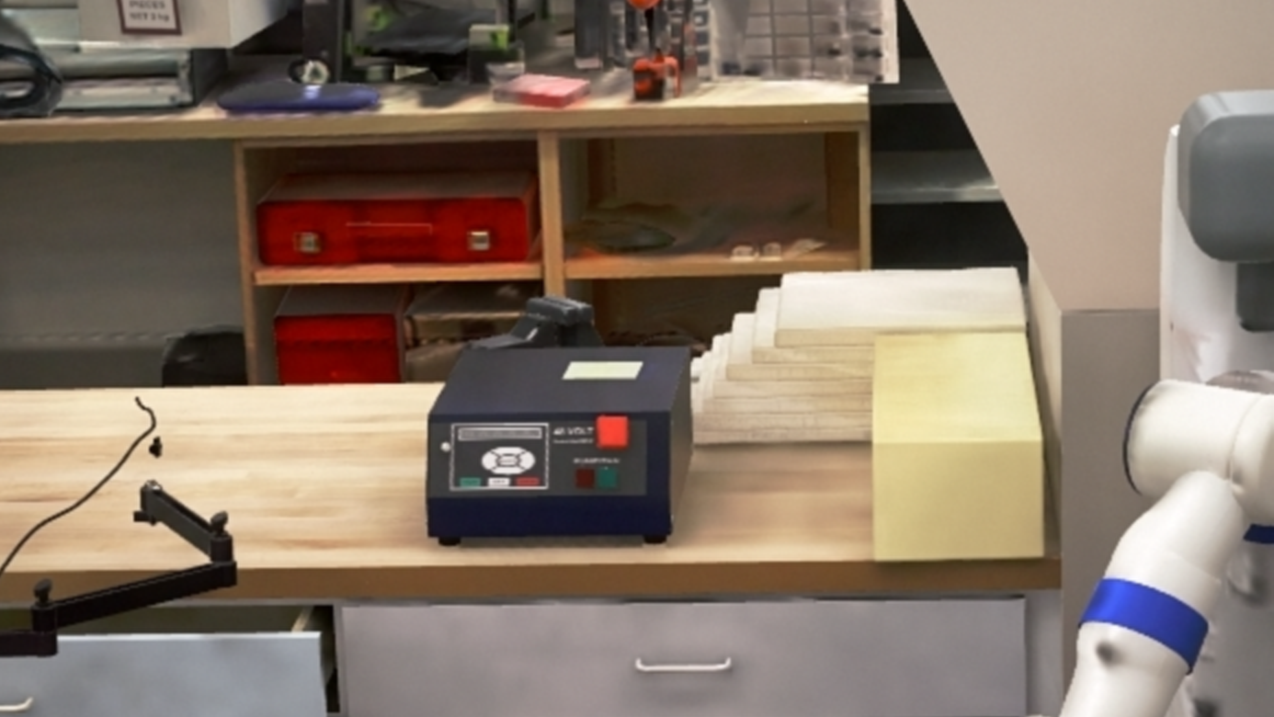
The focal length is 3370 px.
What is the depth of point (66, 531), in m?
3.950
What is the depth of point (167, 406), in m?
4.493
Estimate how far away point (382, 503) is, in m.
4.010
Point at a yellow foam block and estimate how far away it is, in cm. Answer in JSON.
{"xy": [957, 463], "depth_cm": 367.2}
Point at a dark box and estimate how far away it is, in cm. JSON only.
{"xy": [601, 444], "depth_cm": 378.4}
